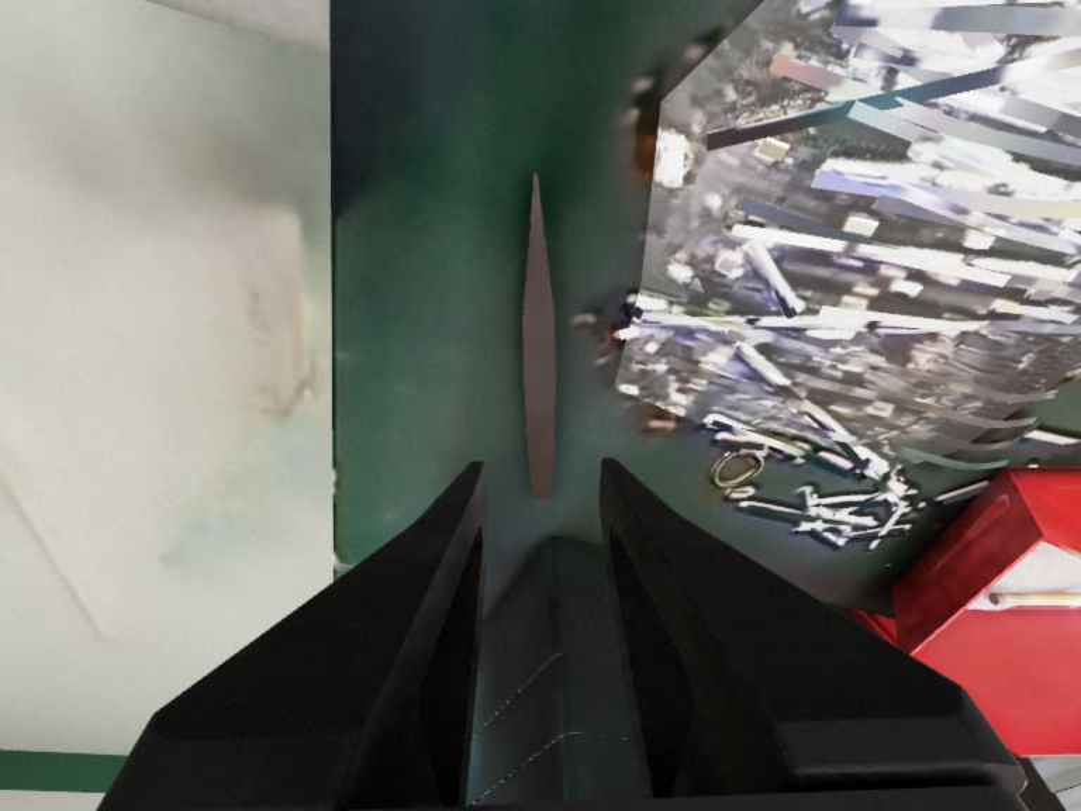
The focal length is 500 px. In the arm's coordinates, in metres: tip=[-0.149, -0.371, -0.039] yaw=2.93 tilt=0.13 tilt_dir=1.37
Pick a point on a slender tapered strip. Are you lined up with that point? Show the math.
Slender tapered strip: pixel (535, 365)
Spot straight below the gripper: (538, 366)
Gap right in the picture ≈ 0.000 m
Gap up in the picture ≈ 0.000 m
Picture right, in the arm's axes = (cos(yaw), sin(yaw)) = (cos(2.93), sin(2.93)) = (-0.978, 0.210)
Picture up, in the arm's axes = (-sin(yaw), cos(yaw)) = (-0.210, -0.978)
Move = gap right · picture right + gap up · picture up = 0.000 · (-0.978, 0.210) + 0.000 · (-0.210, -0.978) = (0.000, 0.000) m
Goal = tip + move = (-0.149, -0.371) + (0.000, 0.000) = (-0.149, -0.371) m
Distance to move = √(0.000² + 0.000²) = 0.000 m
Lined up (within 0.02 m)? 0.000 < 0.02, so yes
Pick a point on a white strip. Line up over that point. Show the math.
White strip: pixel (883, 255)
Spot straight below the gripper: (538, 366)
Gap right in the picture ≈ 0.094 m
Gap up in the picture ≈ 0.031 m
Picture right, in the arm's axes = (cos(yaw), sin(yaw)) = (cos(2.93), sin(2.93)) = (-0.978, 0.210)
Picture up, in the arm's axes = (-sin(yaw), cos(yaw)) = (-0.210, -0.978)
Move = gap right · picture right + gap up · picture up = 0.094 · (-0.978, 0.210) + 0.031 · (-0.210, -0.978) = (-0.098, -0.011) m
Goal = tip + move = (-0.149, -0.371) + (-0.098, -0.011) = (-0.247, -0.382) m
Distance to move = √((-0.098)² + (-0.011)²) = 0.099 m
Lined up already (within 0.02 m)? 0.099 ≥ 0.02, so no
